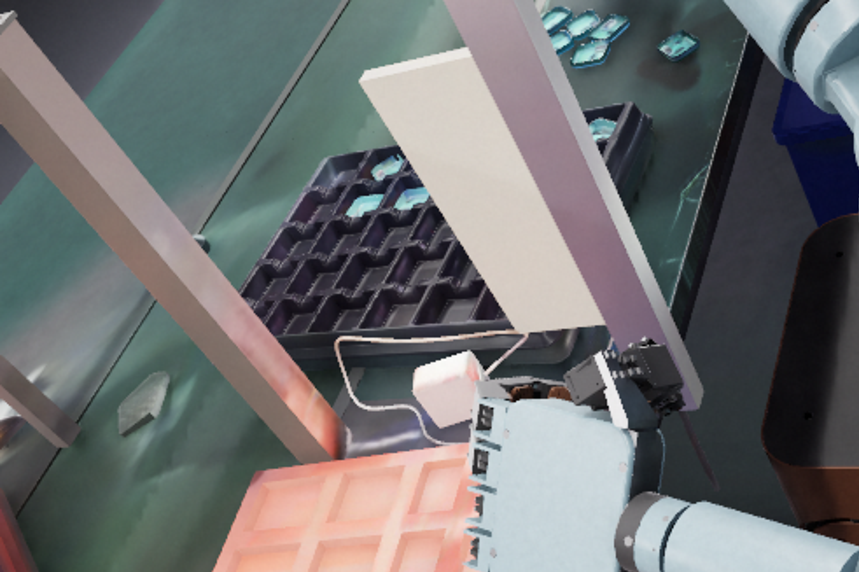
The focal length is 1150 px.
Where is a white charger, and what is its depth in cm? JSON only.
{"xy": [446, 397], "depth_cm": 99.5}
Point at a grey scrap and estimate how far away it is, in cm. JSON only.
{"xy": [142, 410], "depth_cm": 123.1}
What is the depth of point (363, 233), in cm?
120.9
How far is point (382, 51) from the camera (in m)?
1.588
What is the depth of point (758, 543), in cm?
51.9
